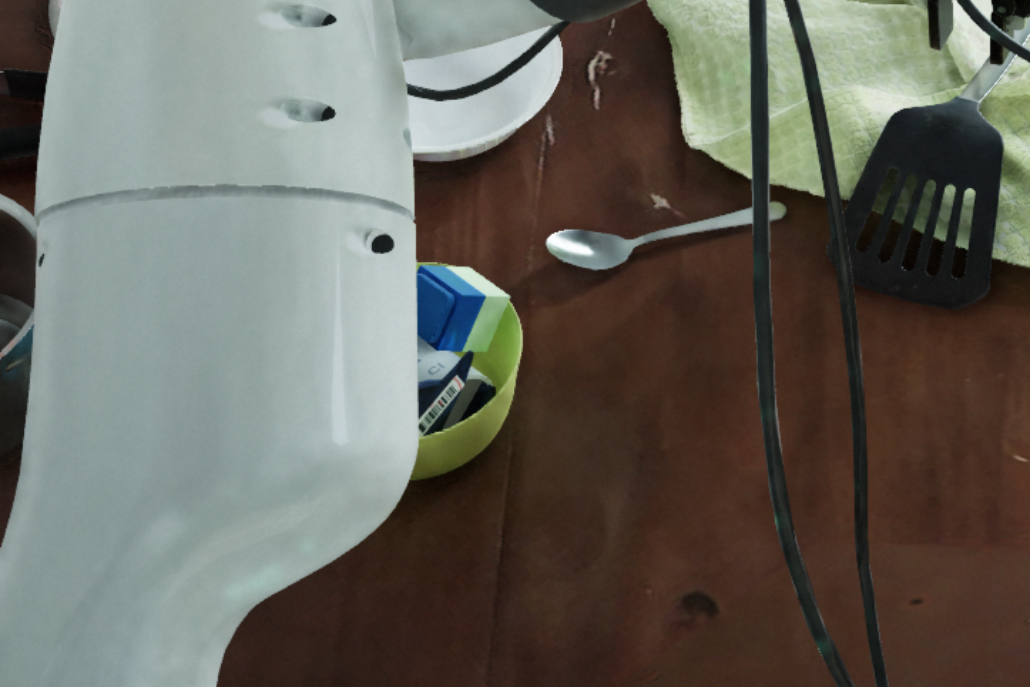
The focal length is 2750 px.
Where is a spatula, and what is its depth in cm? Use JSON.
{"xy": [939, 140], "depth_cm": 146.2}
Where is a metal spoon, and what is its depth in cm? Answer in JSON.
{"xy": [587, 243], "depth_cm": 148.4}
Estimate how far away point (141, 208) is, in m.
0.76
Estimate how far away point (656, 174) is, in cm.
152.8
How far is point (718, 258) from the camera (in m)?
1.48
